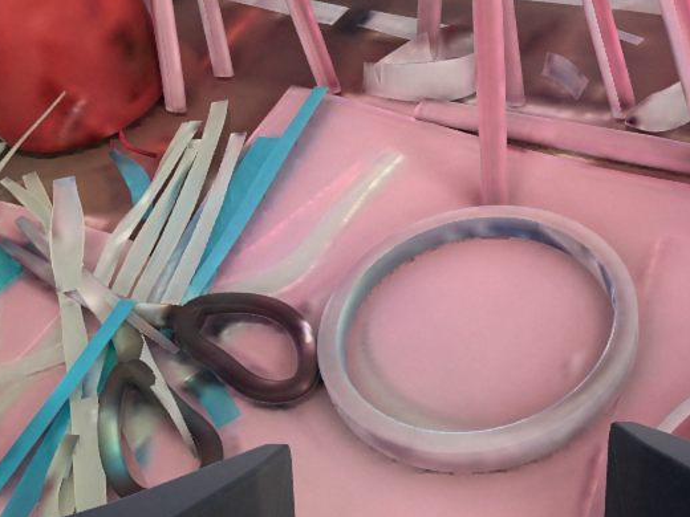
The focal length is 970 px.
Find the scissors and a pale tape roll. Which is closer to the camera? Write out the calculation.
Scissors: at (207, 355), depth ≈ 27.6 cm
Pale tape roll: at (555, 419), depth ≈ 23.8 cm
Compare the depths: 23.8 < 27.6
Closer to the camera: pale tape roll
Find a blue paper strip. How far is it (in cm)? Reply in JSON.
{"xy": [28, 435], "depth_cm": 27.0}
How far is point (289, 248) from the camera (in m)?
0.311
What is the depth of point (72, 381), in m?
0.278
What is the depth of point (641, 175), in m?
0.308
